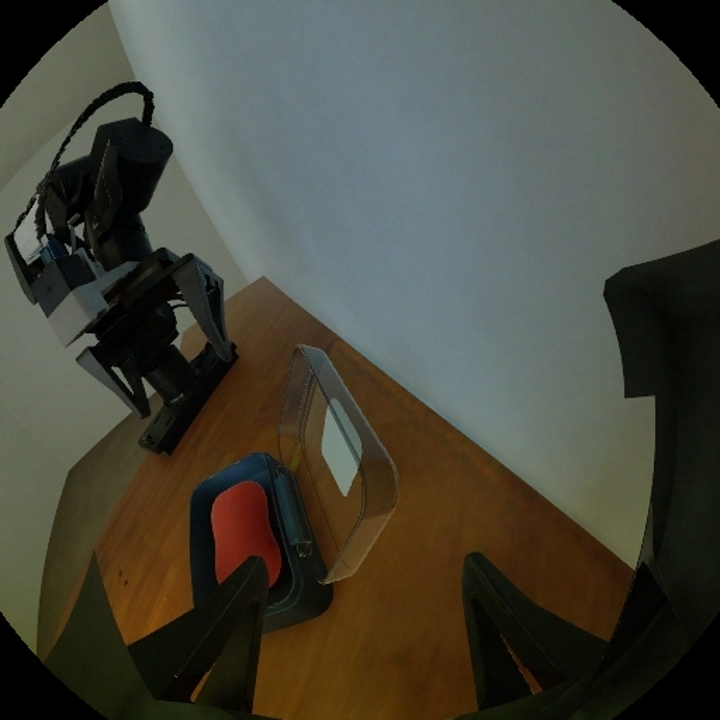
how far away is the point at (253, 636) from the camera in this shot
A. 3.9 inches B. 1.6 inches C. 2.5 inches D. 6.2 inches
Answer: C. 2.5 inches
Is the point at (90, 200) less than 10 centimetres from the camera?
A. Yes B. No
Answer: B. No
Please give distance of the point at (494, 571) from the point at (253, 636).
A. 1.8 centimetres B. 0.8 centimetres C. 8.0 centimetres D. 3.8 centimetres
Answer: C. 8.0 centimetres
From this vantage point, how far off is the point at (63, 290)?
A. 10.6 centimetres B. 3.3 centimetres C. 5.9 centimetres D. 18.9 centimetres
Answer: A. 10.6 centimetres
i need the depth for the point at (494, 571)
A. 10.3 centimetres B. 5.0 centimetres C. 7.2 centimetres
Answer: C. 7.2 centimetres
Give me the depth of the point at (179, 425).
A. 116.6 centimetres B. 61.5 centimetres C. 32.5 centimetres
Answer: C. 32.5 centimetres
